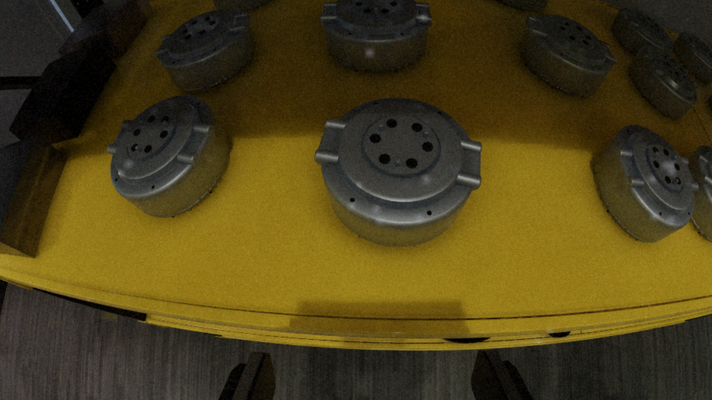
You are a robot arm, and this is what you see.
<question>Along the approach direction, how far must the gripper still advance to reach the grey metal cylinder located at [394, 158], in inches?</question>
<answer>About 2.9 in.</answer>
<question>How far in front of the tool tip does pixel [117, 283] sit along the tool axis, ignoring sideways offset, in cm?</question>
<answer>About 7.2 cm.</answer>
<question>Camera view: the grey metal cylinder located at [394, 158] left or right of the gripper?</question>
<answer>Right.</answer>
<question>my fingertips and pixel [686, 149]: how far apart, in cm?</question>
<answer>About 40.4 cm.</answer>
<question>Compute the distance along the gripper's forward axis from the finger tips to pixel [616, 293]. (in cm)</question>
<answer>About 5.4 cm.</answer>
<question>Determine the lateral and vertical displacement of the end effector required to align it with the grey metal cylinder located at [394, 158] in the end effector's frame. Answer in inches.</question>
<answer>0.5 in right / 3.0 in up.</answer>
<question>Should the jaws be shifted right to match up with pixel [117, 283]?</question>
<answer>No.</answer>
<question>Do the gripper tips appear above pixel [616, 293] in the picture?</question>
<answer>No.</answer>
